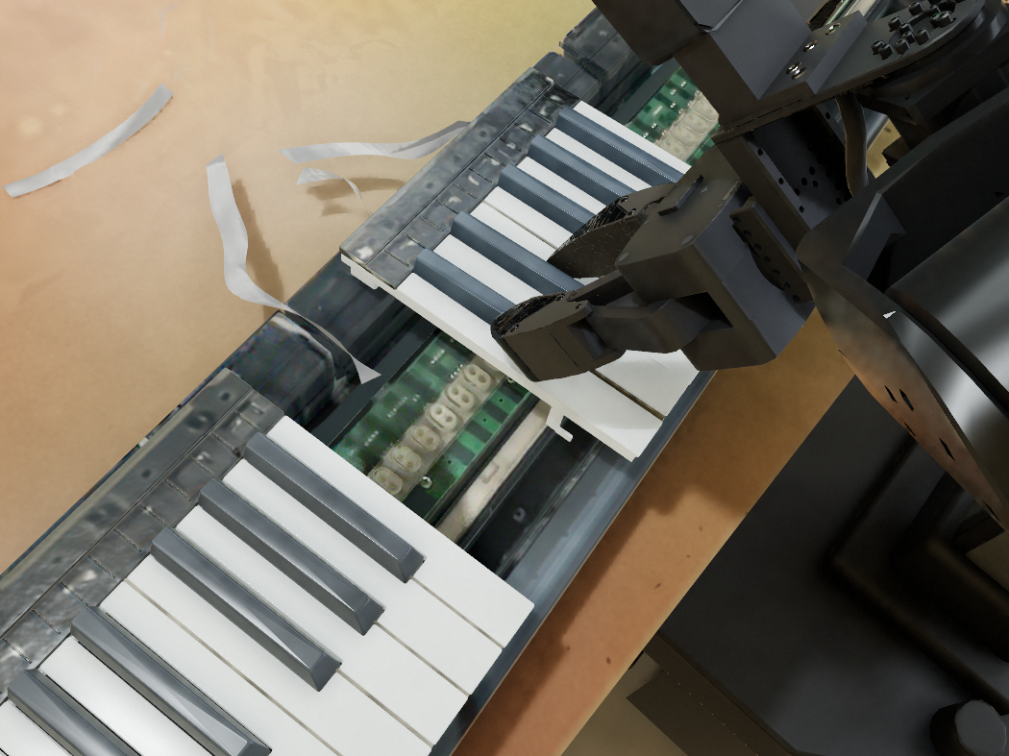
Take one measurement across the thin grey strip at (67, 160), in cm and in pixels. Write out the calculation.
Actual size: about 11.0 cm
Edge pixels: (11, 197), (172, 93)
Apparent size = sqrt((172 - 11)^2 + (197 - 93)^2) = 192 px
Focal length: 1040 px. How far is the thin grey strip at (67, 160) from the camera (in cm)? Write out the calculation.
Distance from the camera = focal length * actual size / apparent size = 1040 * 11.0 / 192 = 59.6 cm
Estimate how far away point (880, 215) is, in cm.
25.8
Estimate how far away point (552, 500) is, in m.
0.53
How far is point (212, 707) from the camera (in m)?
0.40
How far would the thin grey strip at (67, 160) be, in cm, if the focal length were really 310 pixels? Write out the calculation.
Distance from the camera = focal length * actual size / apparent size = 310 * 11.0 / 192 = 17.8 cm
